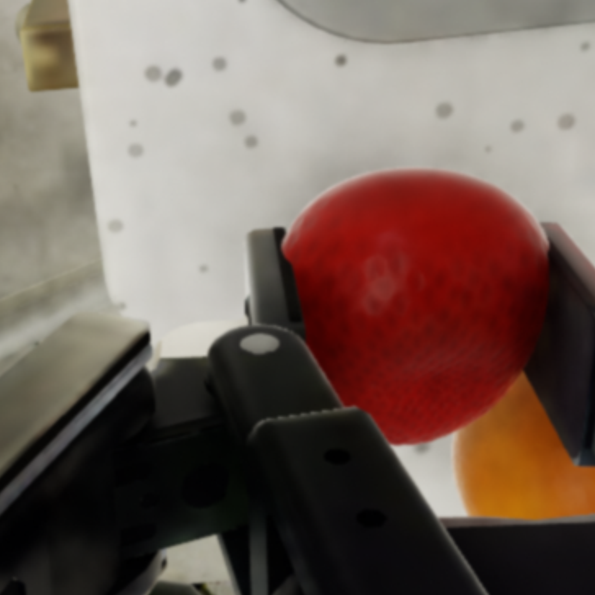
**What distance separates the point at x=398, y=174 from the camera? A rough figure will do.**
15 cm

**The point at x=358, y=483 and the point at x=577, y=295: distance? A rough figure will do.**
6 cm

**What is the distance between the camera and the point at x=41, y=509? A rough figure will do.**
10 cm

